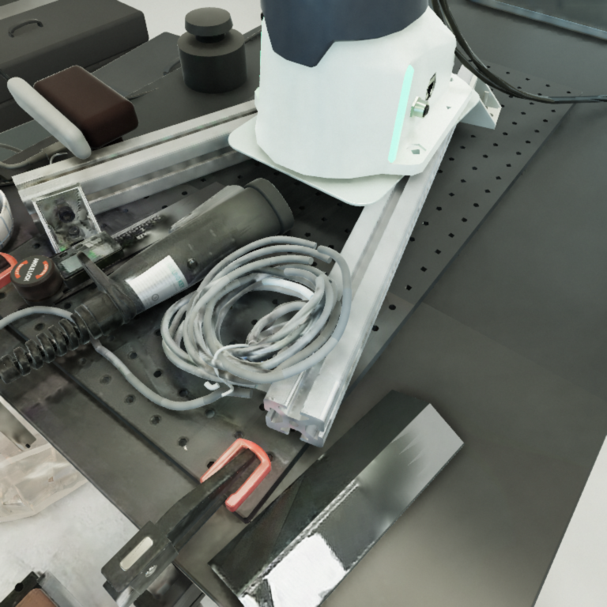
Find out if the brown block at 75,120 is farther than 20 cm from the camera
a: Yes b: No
a
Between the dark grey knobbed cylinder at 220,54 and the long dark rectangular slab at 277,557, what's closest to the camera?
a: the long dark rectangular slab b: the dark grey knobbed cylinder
a
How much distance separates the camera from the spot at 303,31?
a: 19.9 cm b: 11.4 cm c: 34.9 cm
c
